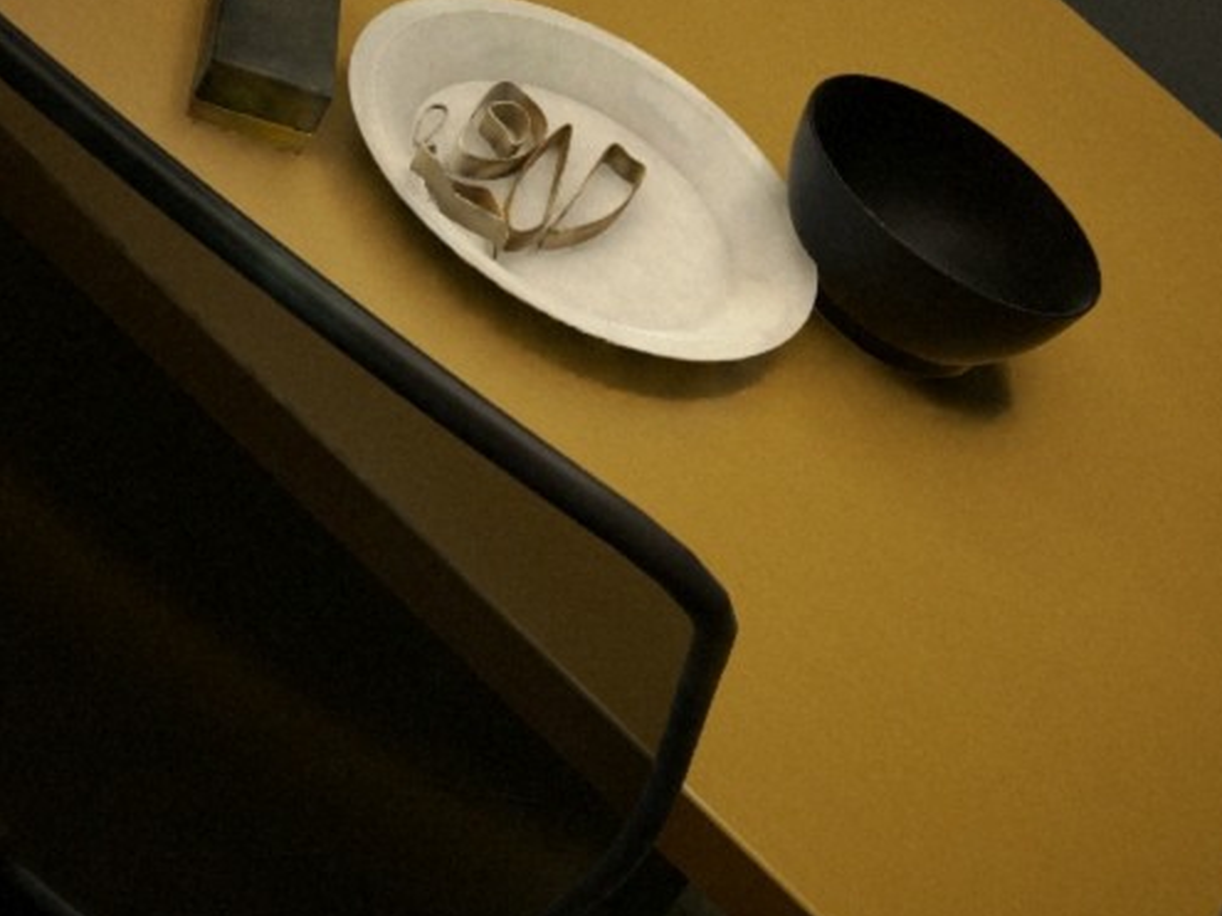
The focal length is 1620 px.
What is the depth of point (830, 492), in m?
0.693
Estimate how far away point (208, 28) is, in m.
0.655
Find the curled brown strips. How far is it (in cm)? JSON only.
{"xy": [514, 243], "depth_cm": 67.5}
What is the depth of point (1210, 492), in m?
0.873
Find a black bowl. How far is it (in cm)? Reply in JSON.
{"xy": [897, 191], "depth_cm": 86.3}
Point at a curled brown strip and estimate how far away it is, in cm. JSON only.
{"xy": [514, 92], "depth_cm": 74.7}
